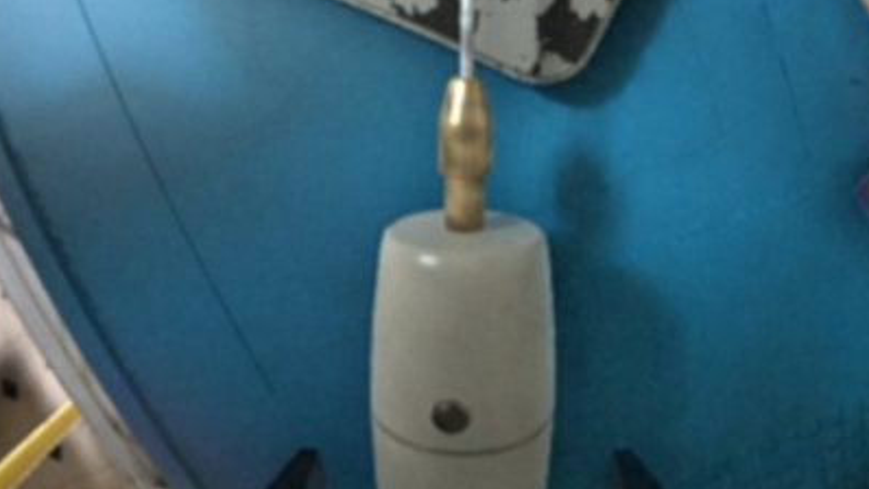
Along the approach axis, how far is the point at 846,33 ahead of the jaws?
3.6 cm
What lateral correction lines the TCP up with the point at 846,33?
Right: 8.3 cm
